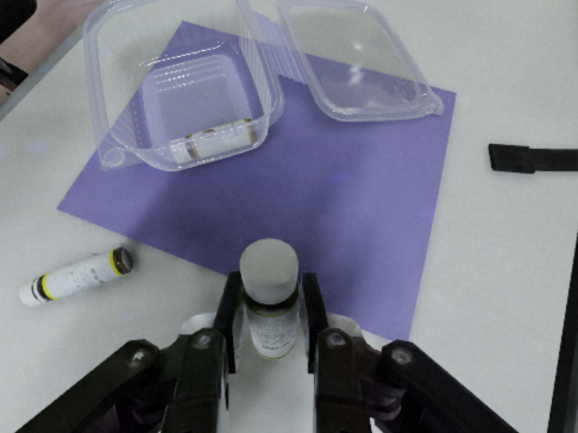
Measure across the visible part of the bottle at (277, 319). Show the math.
True size ≈ 2.2 cm
Edges: (248, 322), (297, 318)
Size in pixels = √((297 − 248)² + (322 − 318)²) = 49 px
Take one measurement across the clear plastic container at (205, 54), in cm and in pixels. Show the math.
True size ≈ 32.5 cm
Edges: (88, 94), (393, 29)
Size in pixels = √((393 − 88)² + (94 − 29)²) = 312 px
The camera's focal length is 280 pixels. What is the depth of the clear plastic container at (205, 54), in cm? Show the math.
Distance from the camera = focal length × true size / size in pixels = 280 × 32.5 / 312 = 29.2 cm
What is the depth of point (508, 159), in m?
0.262
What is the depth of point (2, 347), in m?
0.223
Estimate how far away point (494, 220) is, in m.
0.250
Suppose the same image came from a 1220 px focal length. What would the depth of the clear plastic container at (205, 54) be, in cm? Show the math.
Distance from the camera = focal length × true size / size in pixels = 1220 × 32.5 / 312 = 127.1 cm
